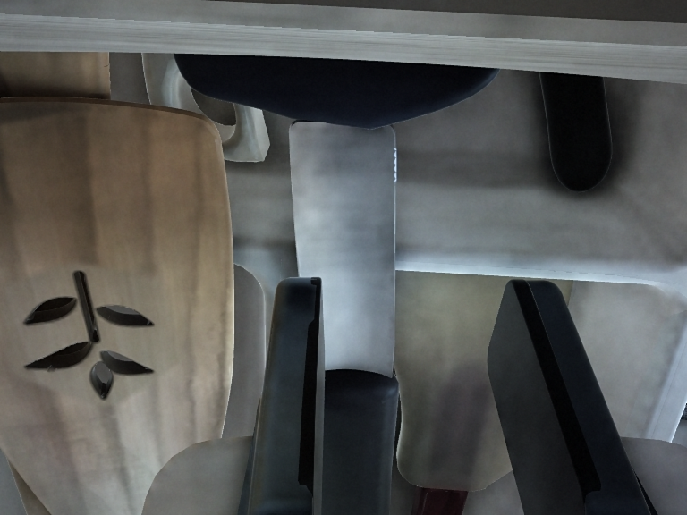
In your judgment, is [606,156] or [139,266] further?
[606,156]

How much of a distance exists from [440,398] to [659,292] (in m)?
0.072

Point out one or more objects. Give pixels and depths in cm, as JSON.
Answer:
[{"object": "drawer organizer", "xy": [676, 327], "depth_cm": 12.8}, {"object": "dark utensil", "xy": [578, 118], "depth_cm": 13.8}]

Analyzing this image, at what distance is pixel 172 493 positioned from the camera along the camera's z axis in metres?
0.063

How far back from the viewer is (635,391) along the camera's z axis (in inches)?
5.60

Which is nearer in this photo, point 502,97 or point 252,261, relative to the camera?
point 252,261

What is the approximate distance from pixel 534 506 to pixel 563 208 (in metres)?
0.084

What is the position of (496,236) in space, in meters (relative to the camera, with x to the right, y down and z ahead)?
(0.034, -0.005, 0.126)

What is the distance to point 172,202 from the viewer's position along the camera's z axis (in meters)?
0.106

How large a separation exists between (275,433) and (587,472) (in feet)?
0.113

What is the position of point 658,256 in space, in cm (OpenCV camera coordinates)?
(6.8, 0.0, 12.2)

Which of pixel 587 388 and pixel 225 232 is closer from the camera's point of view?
pixel 587 388

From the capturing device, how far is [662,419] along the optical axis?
0.451 ft

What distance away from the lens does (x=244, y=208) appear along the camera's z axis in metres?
0.131

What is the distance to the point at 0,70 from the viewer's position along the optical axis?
0.095m

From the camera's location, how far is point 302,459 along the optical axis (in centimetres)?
6.2

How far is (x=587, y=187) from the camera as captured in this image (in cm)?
14.6

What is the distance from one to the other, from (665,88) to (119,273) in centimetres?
12.7
